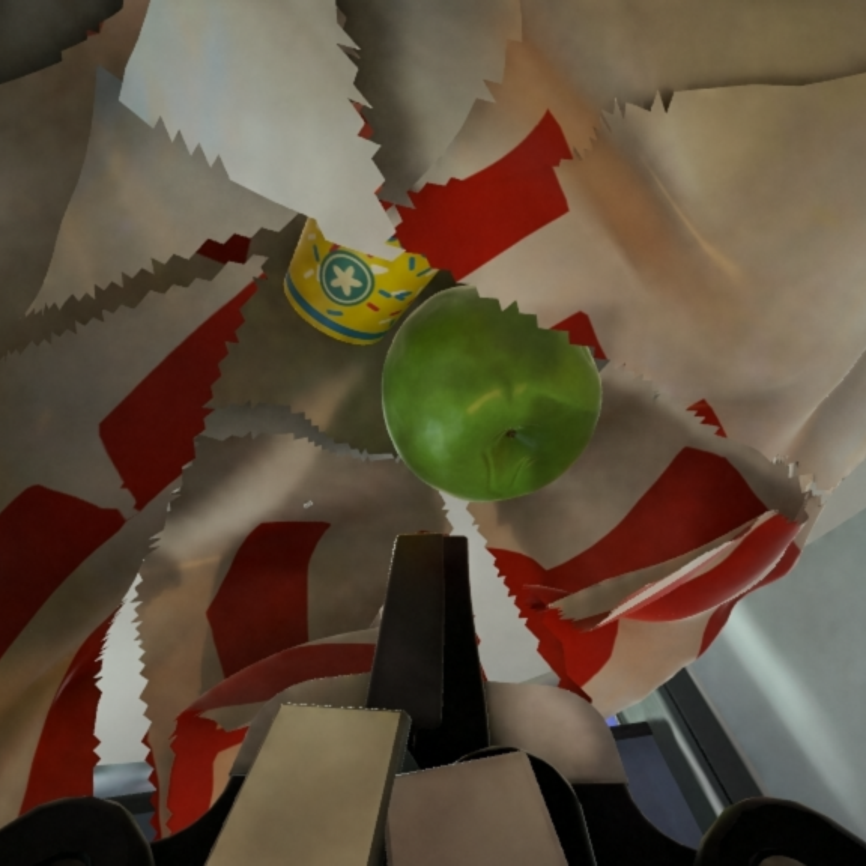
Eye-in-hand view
### I need the approach-axis distance from the fingertips to pixel (854, 158). Use millimetres. Format: JSON
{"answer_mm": 54}

### Which horizontal and vertical shift centers the end effector on pixel (528, 203), in millimetres? Format: JSON Count left and down as positive.
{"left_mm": -18, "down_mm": -55}

### how far pixel (779, 39) from gripper fingers
Use millimetres. Format: JSON
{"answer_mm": 116}

### Should the TCP slide left or right to align with pixel (854, 158)? Format: JSON
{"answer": "right"}

### How far does the hand need to go straight ahead to be even with pixel (528, 203), in millimetres? Format: JSON
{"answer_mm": 49}

